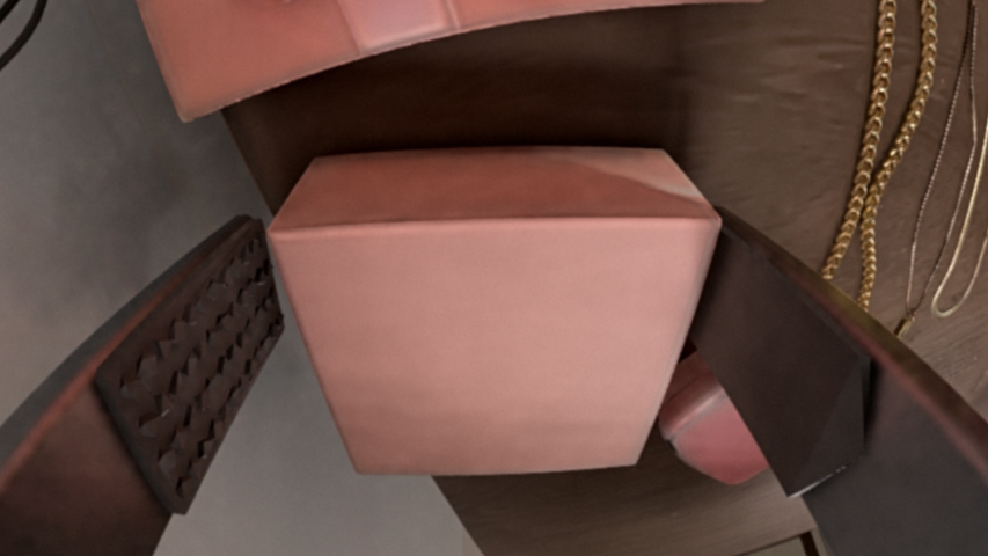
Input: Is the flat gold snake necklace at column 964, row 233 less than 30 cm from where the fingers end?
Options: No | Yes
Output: Yes
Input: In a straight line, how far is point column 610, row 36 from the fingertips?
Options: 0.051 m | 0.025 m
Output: 0.051 m
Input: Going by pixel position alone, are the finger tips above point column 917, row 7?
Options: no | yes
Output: no
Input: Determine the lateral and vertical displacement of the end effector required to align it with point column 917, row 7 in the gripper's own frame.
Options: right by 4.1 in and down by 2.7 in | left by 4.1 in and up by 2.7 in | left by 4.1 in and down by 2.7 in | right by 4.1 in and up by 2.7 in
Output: right by 4.1 in and up by 2.7 in
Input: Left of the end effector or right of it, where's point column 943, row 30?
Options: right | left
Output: right
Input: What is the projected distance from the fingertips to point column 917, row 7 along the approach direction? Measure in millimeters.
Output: 6 mm
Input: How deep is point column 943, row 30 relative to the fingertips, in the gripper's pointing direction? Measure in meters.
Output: 0.007 m
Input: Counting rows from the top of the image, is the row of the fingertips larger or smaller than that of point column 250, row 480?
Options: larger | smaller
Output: smaller
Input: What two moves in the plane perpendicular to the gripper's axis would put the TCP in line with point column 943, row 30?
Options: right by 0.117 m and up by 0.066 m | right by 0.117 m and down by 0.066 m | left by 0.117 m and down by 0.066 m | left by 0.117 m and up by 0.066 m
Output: right by 0.117 m and up by 0.066 m
